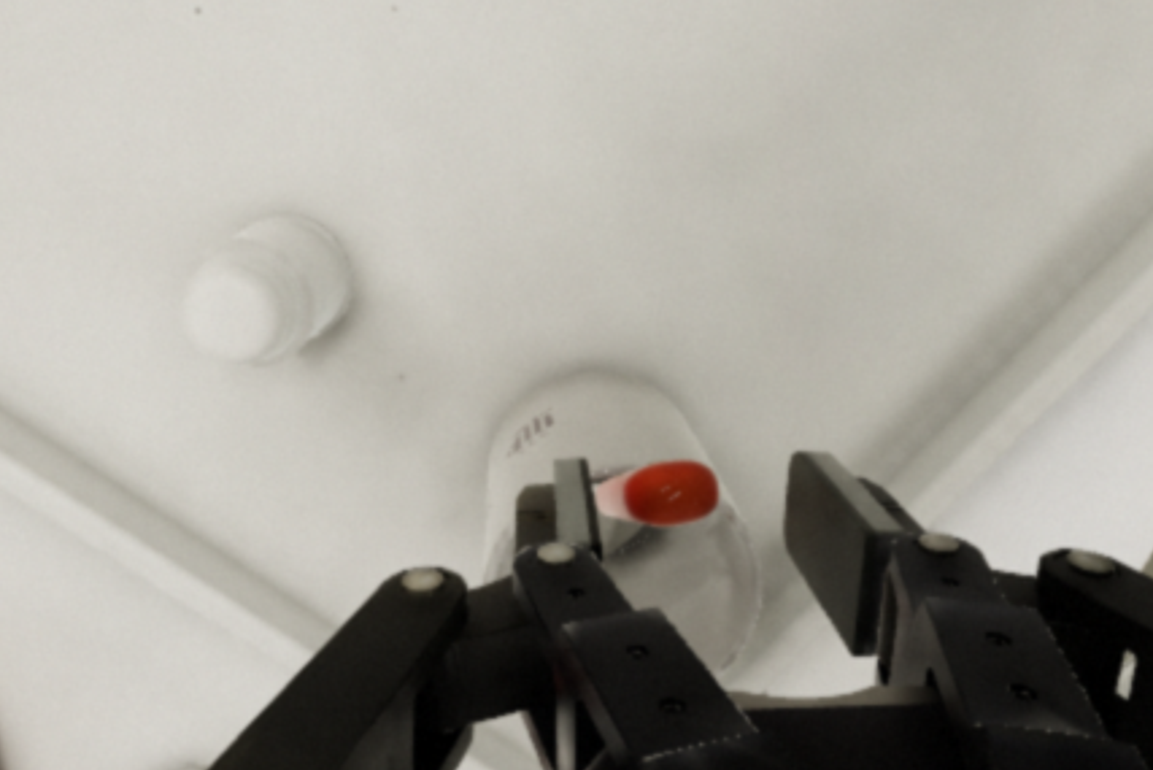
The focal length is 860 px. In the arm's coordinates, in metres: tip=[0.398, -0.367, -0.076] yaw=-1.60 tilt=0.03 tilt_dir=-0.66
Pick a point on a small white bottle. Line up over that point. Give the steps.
Small white bottle: pixel (274, 258)
Going straight down, the gripper lands at: (666, 467)
Error right in the image ≈ -0.101 m
Error up in the image ≈ 0.035 m
Image right, in the arm's axes = (cos(yaw), sin(yaw)) = (cos(-1.60), sin(-1.60)) = (-0.029, -1.000)
Image up, in the arm's axes = (-sin(yaw), cos(yaw)) = (1.000, -0.029)
Move = error right * image right + error up * image up = -0.101 * (-0.029, -1.000) + 0.035 * (1.000, -0.029) = (0.038, 0.100) m
New position = tip + move = (0.398, -0.367) + (0.038, 0.100) = (0.436, -0.267) m
Distance to move = sqrt(0.038^2 + 0.100^2) = 0.107 m
Lined up already (within 0.02 m)? 0.107 >= 0.02, so no
